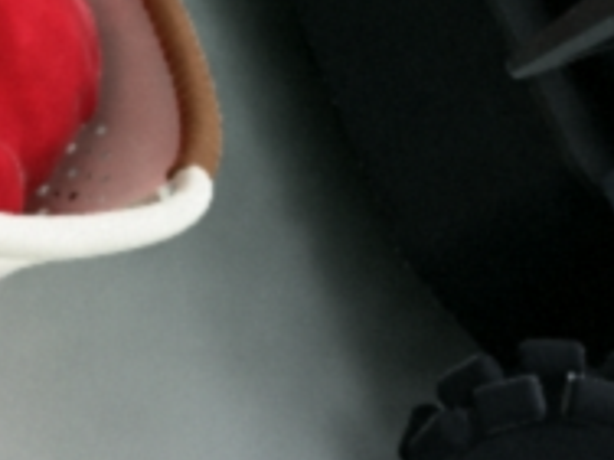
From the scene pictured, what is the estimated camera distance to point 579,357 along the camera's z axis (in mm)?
729

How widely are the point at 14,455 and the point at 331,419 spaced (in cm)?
22.8

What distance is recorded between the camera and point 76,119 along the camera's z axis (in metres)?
0.536

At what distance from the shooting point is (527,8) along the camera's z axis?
0.829m

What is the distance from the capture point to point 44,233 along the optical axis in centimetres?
40.5

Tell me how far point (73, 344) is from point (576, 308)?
28.6cm

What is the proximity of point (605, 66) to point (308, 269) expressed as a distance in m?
0.191

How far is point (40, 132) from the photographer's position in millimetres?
520

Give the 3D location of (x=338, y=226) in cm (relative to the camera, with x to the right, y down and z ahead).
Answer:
(1.8, -0.2, 90.6)

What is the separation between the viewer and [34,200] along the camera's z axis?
21.72 inches

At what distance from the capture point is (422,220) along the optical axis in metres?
0.822

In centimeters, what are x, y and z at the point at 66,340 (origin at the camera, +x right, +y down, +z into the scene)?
(-9.9, 4.6, 65.8)

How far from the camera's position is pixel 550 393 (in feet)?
2.410

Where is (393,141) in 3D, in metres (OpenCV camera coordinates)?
(0.046, -0.047, 0.839)

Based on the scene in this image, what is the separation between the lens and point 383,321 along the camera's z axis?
0.890m

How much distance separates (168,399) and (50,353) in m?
0.068
